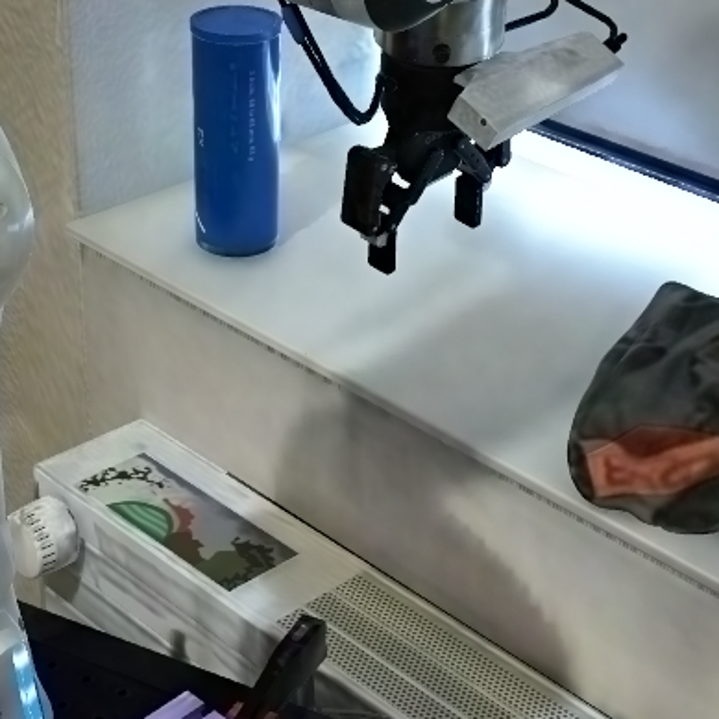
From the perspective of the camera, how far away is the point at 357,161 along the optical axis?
3.522ft

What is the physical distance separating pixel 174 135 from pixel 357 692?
584mm

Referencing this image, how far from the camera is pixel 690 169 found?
1.460 m

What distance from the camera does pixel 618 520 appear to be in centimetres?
107.1

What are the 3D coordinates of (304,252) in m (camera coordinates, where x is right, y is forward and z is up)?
(-0.049, 1.398, 0.095)

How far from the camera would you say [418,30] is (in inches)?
40.20

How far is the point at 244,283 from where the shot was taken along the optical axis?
134.3 cm

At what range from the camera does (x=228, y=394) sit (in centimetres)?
137.1

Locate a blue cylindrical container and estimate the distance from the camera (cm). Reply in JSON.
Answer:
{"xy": [219, 113], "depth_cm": 131.5}

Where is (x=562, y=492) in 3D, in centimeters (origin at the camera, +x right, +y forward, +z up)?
(13.9, 109.7, -9.1)

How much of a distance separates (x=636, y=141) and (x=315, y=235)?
12.62 inches

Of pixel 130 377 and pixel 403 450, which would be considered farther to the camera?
pixel 130 377

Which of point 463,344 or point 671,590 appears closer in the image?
point 671,590

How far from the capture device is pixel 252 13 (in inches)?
52.30

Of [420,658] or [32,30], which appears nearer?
[420,658]

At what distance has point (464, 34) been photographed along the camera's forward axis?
1022 millimetres

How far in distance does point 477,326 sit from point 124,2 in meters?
0.428

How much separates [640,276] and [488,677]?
39.3 centimetres

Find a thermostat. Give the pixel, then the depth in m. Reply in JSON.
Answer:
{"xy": [43, 544], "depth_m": 1.343}

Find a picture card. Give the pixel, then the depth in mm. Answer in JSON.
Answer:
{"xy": [134, 490], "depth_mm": 1367}
